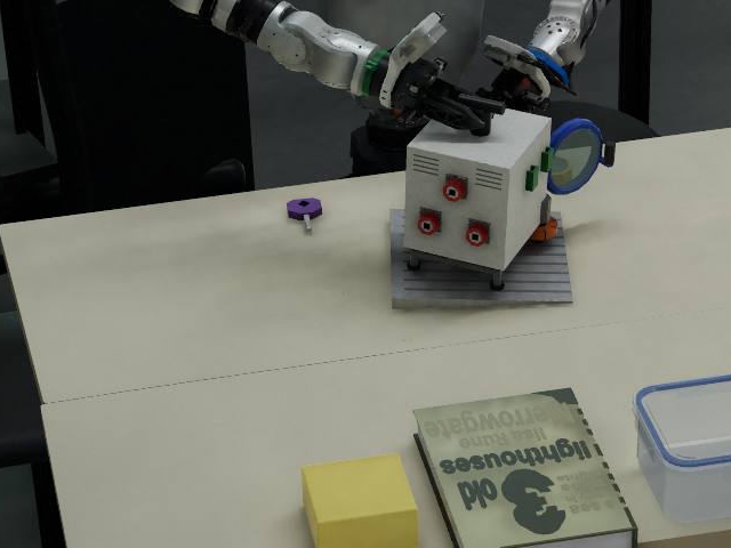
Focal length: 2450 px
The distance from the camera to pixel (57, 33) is 3.51 metres.
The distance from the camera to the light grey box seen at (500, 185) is 2.65 metres.
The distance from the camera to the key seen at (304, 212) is 2.88 metres.
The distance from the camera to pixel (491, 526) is 2.31 metres.
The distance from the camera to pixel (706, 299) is 2.70 metres.
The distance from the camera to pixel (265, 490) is 2.43 metres.
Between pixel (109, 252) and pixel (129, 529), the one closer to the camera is pixel (129, 529).
